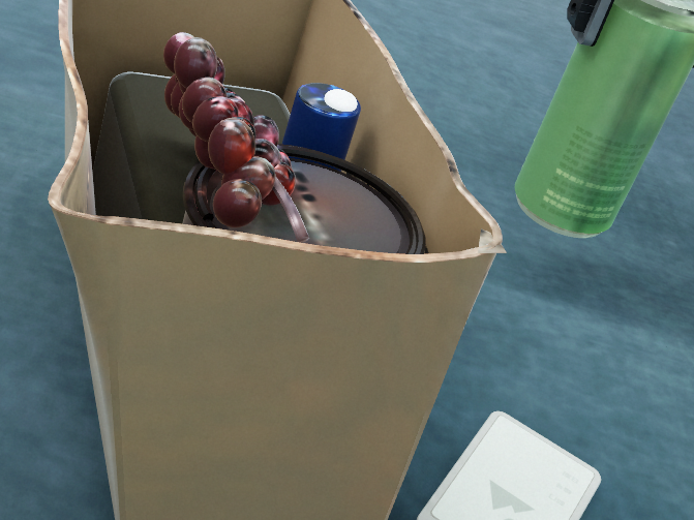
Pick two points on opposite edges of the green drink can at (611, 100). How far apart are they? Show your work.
Actual size ≈ 5.7 cm
Edges: (562, 76), (661, 126)
Apparent size = √((661 − 562)² + (126 − 76)²) = 111 px
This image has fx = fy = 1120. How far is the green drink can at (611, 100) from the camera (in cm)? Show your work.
Distance from the camera = focal length × actual size ÷ apparent size = 1120 × 5.7 ÷ 111 = 57.5 cm
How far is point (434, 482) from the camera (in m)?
0.49
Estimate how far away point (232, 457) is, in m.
0.40
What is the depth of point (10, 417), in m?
0.46
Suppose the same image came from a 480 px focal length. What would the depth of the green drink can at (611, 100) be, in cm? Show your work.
Distance from the camera = focal length × actual size ÷ apparent size = 480 × 5.7 ÷ 111 = 24.6 cm
